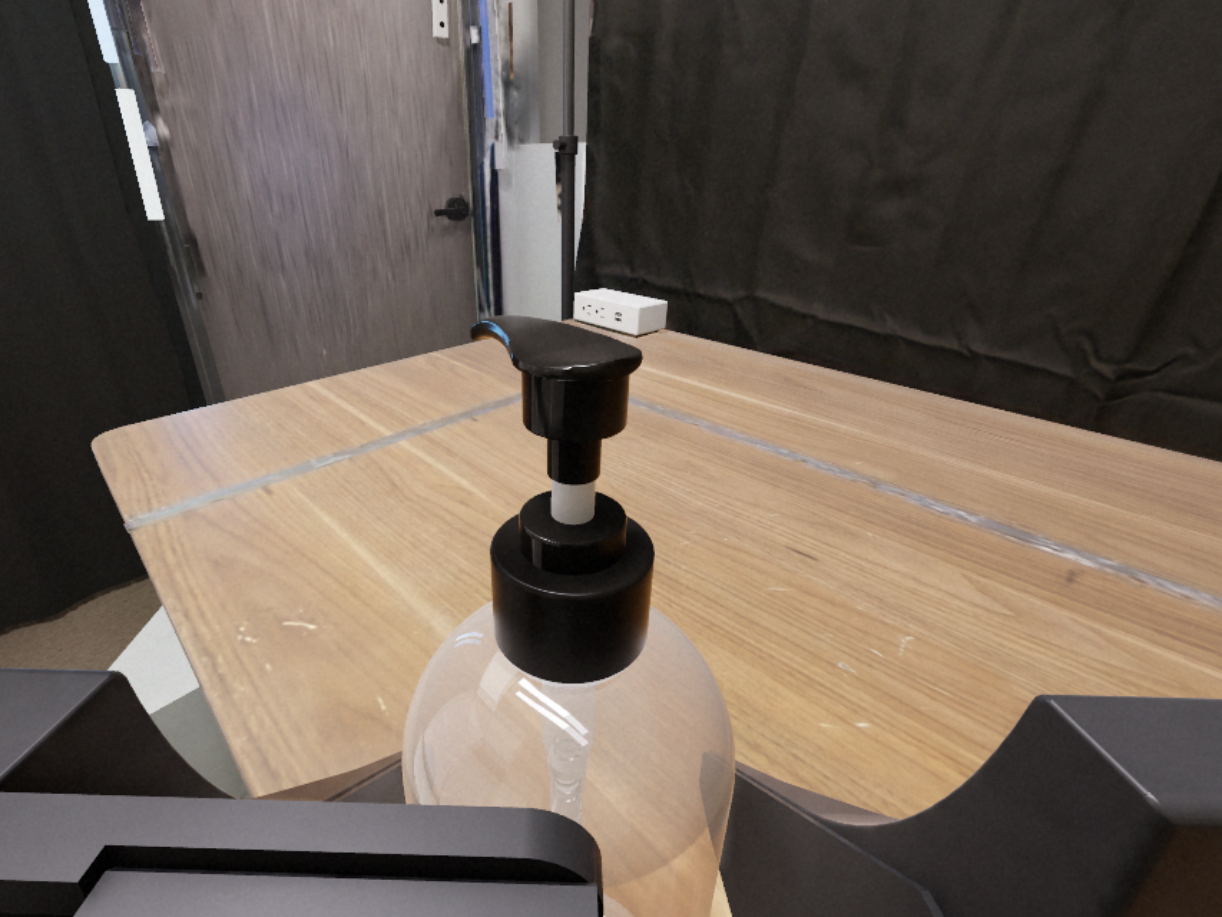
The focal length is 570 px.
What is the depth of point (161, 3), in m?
1.366
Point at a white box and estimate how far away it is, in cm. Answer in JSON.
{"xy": [638, 310], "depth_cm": 85.9}
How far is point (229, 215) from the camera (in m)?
1.595
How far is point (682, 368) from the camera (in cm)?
75.0
